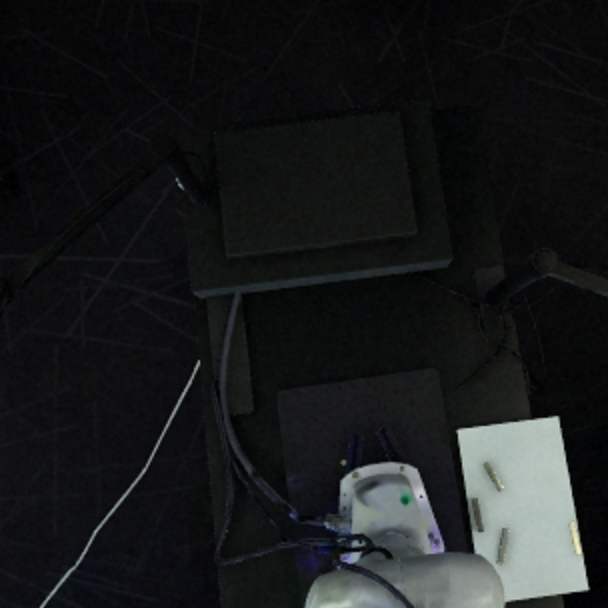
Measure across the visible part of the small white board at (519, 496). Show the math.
Physical size ≈ 30.4 cm
Edges: (508, 422), (535, 597)
Size in the image = √((535 − 508)² + (597 − 422)²) = 177 px
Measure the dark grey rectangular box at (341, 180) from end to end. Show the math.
Physical size ≈ 34.6 cm
Edges: (220, 196), (407, 172)
Size in the image = √((407 − 220)² + (196 − 172)²) = 189 px
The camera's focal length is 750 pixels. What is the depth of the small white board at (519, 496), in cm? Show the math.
Distance = focal length × physical size ÷ size in the image = 750 × 30.4 ÷ 177 = 128.8 cm
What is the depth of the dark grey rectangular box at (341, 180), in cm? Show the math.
Distance = focal length × physical size ÷ size in the image = 750 × 34.6 ÷ 189 = 137.3 cm
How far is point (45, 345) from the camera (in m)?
2.299
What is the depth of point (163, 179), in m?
2.413
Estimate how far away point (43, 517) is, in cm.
219.7
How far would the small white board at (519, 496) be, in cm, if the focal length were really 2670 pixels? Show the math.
Distance = focal length × physical size ÷ size in the image = 2670 × 30.4 ÷ 177 = 458.6 cm
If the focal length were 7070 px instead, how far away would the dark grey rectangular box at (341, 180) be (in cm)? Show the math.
Distance = focal length × physical size ÷ size in the image = 7070 × 34.6 ÷ 189 = 1294.3 cm
